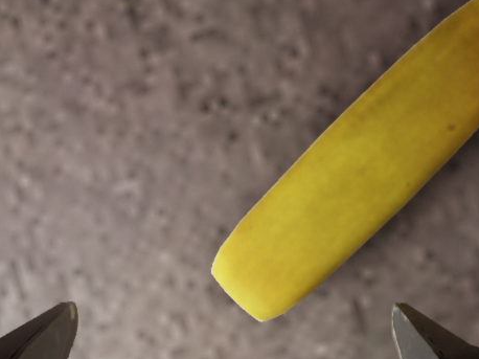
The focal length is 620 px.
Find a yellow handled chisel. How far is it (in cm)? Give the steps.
Location: (284, 263)
Edge pixels: (363, 93), (439, 170)
Size in pixels = sqrt((439 - 363)**2 + (170 - 93)**2) = 108 px
True size ~ 3.1 cm
Distance from the camera = focal length * true size / size in pixels = 620 * 3.1 / 108 = 17.8 cm
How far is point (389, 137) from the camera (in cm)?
17.2
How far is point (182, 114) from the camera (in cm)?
21.1
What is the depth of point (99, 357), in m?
0.21
